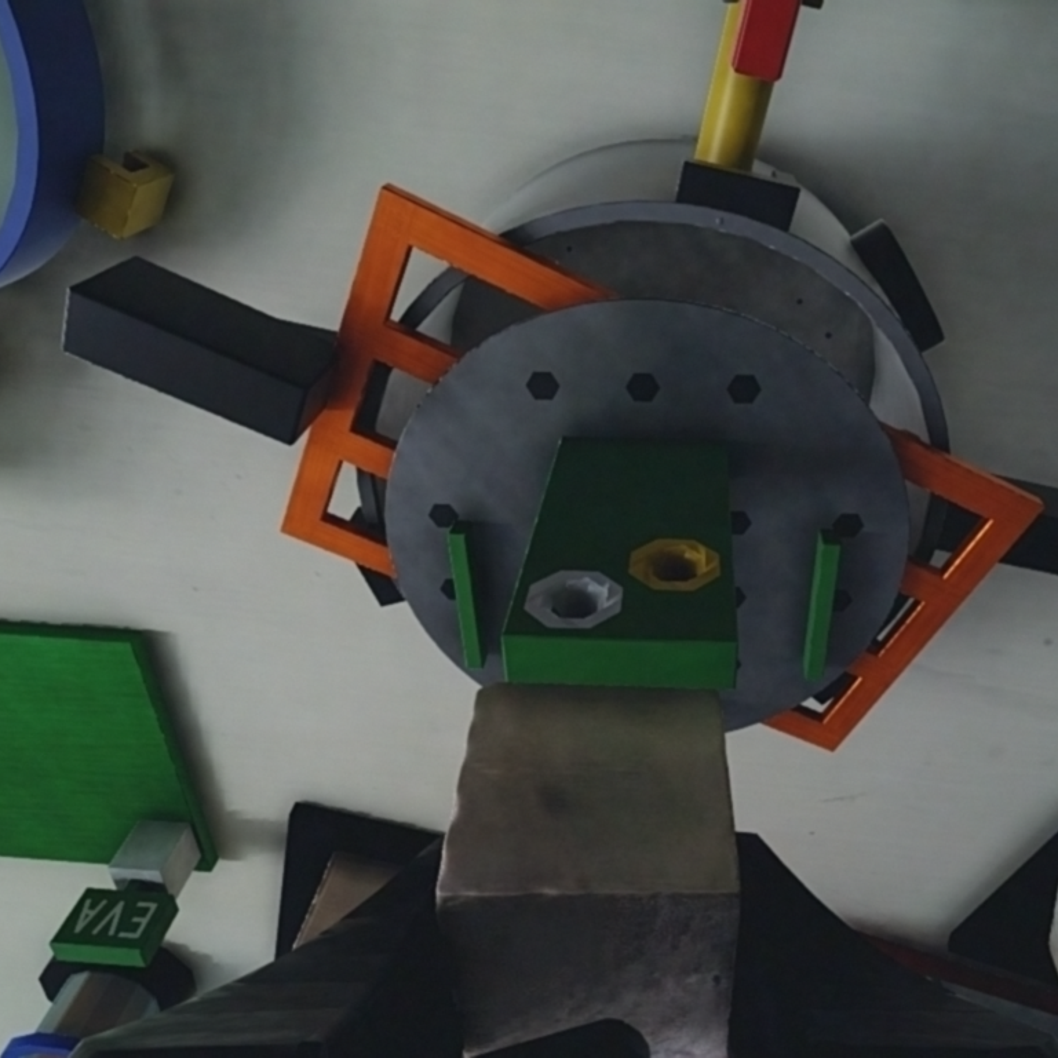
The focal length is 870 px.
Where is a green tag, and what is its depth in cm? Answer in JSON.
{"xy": [91, 937], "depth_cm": 33.1}
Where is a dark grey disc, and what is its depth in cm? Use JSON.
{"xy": [659, 460], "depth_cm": 17.0}
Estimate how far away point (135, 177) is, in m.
0.22
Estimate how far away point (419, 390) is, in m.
0.23
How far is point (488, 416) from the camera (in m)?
0.18
